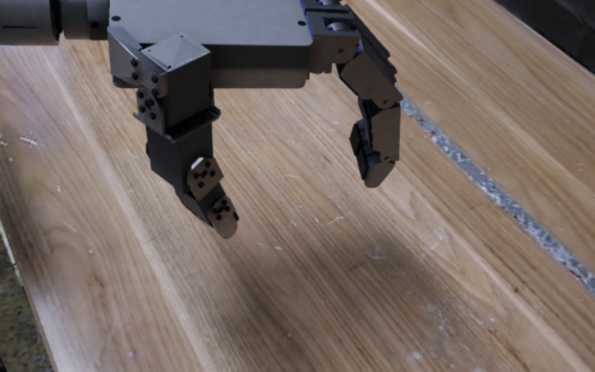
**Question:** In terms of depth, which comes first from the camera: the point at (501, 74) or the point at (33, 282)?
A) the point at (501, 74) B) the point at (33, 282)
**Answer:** B)

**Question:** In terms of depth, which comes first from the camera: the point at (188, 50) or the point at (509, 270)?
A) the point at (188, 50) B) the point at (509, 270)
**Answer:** A)

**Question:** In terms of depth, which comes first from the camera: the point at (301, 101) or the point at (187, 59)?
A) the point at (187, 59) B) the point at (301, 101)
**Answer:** A)

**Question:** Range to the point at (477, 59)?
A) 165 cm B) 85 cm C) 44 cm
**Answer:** B)

